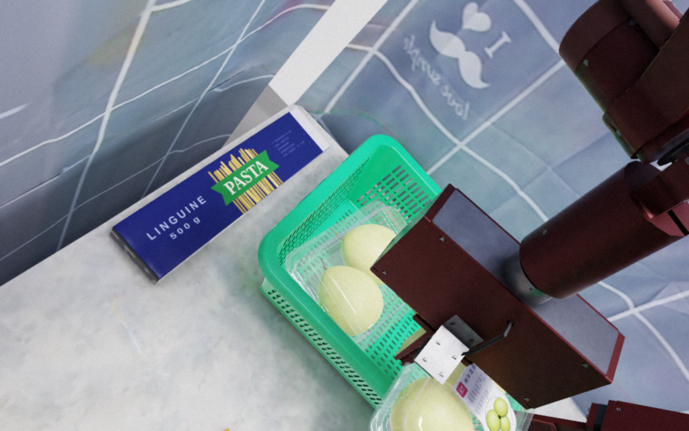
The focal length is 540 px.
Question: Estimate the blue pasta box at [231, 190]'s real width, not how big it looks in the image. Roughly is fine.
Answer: 0.07 m

